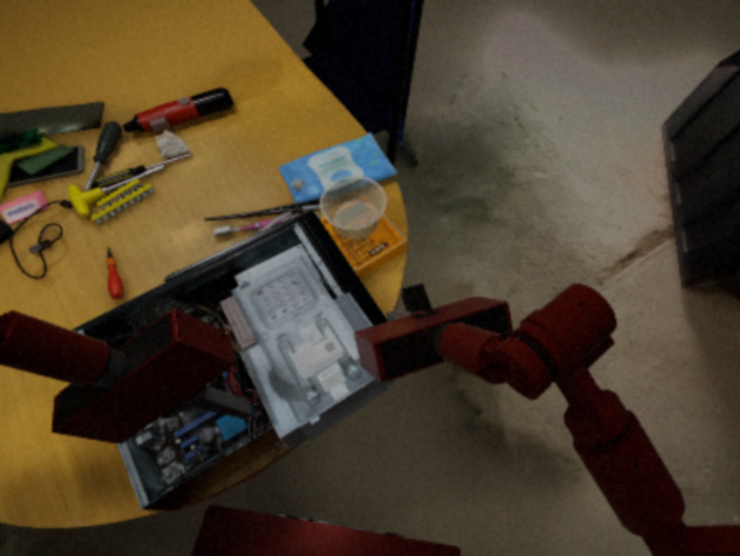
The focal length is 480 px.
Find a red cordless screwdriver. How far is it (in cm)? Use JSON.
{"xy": [195, 112], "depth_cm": 94.8}
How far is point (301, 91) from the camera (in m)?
1.029
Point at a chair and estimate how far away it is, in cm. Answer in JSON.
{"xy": [395, 131], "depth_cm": 135.3}
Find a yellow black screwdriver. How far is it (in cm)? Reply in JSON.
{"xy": [101, 183], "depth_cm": 87.9}
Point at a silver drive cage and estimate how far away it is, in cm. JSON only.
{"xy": [299, 324], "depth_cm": 66.3}
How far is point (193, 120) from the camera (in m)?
0.966
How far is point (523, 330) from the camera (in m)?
0.383
